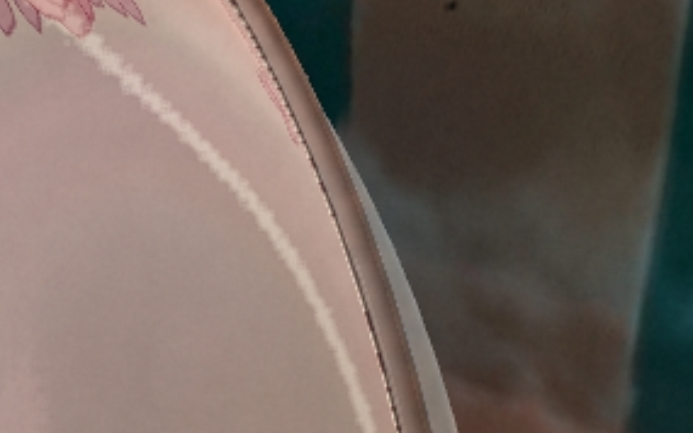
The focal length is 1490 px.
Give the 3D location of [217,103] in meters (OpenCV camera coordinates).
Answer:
(-0.013, -0.012, 0.155)

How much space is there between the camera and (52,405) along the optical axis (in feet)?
0.640

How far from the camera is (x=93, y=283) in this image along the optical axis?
187mm

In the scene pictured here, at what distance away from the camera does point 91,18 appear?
168mm

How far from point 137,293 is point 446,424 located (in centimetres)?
7.7

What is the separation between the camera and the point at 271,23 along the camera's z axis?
107mm

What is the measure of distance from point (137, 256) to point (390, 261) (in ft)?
0.240

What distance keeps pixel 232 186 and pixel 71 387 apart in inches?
1.79

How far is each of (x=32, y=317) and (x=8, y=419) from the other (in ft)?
0.052

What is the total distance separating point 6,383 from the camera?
205 millimetres

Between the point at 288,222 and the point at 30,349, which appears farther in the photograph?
the point at 30,349

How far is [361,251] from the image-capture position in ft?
0.324

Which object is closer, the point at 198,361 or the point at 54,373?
the point at 198,361

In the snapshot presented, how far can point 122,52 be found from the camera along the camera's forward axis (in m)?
0.168

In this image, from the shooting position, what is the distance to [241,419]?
6.37 inches

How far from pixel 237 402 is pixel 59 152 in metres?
0.045

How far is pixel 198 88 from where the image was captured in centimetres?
15.8

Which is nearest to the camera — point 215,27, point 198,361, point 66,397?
point 215,27

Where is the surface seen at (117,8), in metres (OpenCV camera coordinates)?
(-0.025, -0.022, 0.162)

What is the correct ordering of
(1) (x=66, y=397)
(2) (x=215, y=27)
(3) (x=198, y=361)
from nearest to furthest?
(2) (x=215, y=27), (3) (x=198, y=361), (1) (x=66, y=397)

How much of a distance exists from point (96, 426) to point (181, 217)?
0.032m

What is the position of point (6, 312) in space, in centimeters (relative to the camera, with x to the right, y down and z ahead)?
(-4.6, 1.3, 20.4)

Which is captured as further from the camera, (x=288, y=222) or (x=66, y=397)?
(x=66, y=397)
